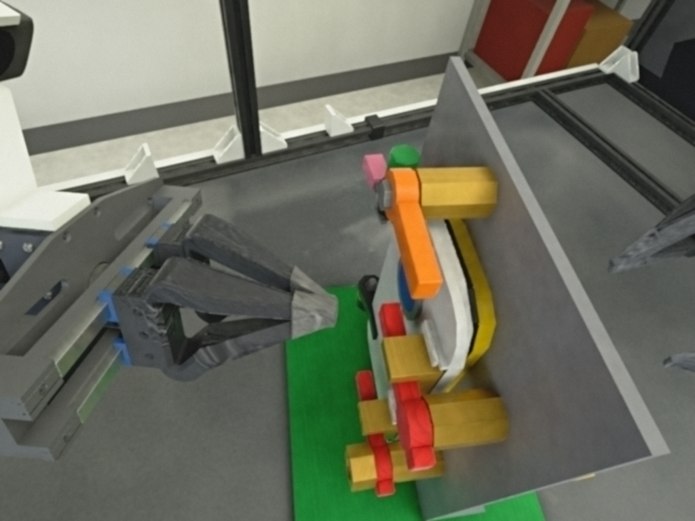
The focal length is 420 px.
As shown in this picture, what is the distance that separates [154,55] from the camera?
1.395 meters

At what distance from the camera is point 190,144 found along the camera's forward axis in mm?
1567

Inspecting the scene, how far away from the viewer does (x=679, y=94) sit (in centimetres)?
63.0

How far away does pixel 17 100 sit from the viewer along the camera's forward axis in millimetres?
1316

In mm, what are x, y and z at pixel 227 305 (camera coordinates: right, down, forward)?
(-48, 18, 164)

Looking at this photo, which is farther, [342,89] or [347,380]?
[342,89]

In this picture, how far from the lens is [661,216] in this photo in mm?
490

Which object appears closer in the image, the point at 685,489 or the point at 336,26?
the point at 685,489

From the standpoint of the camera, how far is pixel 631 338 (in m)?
0.388

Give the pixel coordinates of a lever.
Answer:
[381,480]

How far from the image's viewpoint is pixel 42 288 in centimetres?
15.4

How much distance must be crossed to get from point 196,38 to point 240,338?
5.038ft

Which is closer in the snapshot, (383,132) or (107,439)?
(107,439)

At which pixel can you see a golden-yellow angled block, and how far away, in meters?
[402,355], 0.170 meters

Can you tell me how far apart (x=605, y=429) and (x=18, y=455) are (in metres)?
0.180

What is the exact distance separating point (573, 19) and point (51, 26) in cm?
181.7

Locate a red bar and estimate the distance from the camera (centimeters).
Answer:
[419, 426], 15.8 centimeters

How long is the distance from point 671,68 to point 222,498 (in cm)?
81.6

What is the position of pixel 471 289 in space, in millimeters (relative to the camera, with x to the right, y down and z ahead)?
(50, 12, 166)

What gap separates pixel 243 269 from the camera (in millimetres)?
192
